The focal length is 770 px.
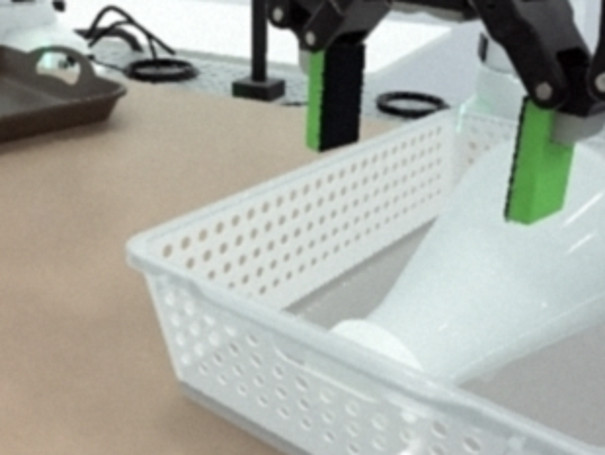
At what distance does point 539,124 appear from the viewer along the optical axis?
240 millimetres

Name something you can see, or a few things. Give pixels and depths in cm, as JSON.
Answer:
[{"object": "white basket", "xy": [580, 407], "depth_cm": 35.1}]

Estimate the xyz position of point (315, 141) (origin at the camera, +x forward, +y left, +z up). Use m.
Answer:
(0.313, -0.005, 0.035)

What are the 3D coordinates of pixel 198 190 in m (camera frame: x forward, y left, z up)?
(0.582, 0.079, 0.028)

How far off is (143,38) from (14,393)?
1.501 meters

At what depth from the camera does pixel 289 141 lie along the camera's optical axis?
27.37 inches

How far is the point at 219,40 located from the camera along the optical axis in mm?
1747

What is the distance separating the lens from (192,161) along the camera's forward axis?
0.641 m

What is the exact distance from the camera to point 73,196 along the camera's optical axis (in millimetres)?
564

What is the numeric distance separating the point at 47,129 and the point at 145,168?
12.7 centimetres

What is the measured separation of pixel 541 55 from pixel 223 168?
0.417 meters

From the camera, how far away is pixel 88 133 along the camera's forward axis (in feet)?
2.293

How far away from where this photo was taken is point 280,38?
1787mm

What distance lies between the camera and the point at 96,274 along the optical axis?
456mm
